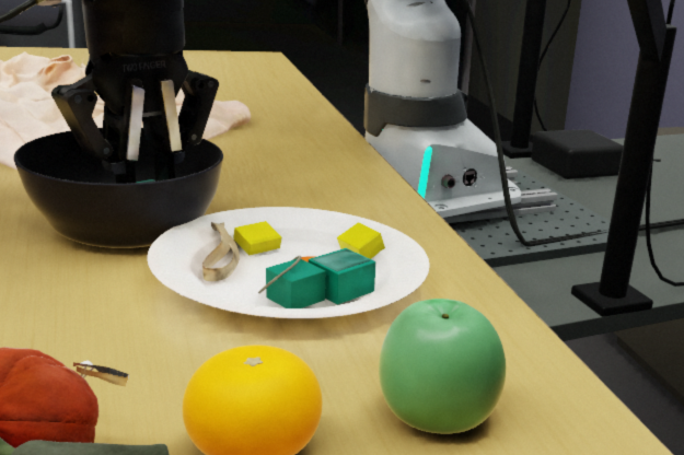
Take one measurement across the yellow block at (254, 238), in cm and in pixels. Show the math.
Real size ≈ 3.6 cm
Opposite edges: (237, 242), (277, 233)
Size in the image = √((277 − 237)² + (242 − 233)²) = 41 px
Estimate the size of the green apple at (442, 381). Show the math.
Real size ≈ 8.3 cm
Opposite edges: (442, 298), (442, 434)
Size in the image = 434 − 298 = 136 px
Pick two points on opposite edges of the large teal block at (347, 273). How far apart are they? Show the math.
Real size ≈ 4.4 cm
Opposite edges: (325, 281), (376, 263)
Size in the image = √((376 − 325)² + (281 − 263)²) = 54 px
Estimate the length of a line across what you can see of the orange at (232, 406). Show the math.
Real size ≈ 7.5 cm
Opposite edges: (182, 406), (321, 406)
Size in the image = 321 − 182 = 139 px
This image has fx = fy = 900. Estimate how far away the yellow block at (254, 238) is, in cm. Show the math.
Depth = focal length × real size ÷ size in the image = 900 × 3.6 ÷ 41 = 79.0 cm
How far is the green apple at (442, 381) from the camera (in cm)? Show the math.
Depth = focal length × real size ÷ size in the image = 900 × 8.3 ÷ 136 = 54.9 cm
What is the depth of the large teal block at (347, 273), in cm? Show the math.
Depth = focal length × real size ÷ size in the image = 900 × 4.4 ÷ 54 = 73.3 cm
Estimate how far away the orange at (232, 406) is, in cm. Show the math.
Depth = focal length × real size ÷ size in the image = 900 × 7.5 ÷ 139 = 48.6 cm
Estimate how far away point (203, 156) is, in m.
0.84
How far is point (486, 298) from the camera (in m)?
0.74
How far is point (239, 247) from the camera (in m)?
0.79
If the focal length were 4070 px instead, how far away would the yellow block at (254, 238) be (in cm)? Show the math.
Depth = focal length × real size ÷ size in the image = 4070 × 3.6 ÷ 41 = 357.4 cm
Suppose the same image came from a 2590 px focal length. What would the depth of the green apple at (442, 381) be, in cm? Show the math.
Depth = focal length × real size ÷ size in the image = 2590 × 8.3 ÷ 136 = 158.1 cm
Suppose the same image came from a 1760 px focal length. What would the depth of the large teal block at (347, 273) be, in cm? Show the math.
Depth = focal length × real size ÷ size in the image = 1760 × 4.4 ÷ 54 = 143.4 cm
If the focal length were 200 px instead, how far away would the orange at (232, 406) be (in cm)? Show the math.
Depth = focal length × real size ÷ size in the image = 200 × 7.5 ÷ 139 = 10.8 cm
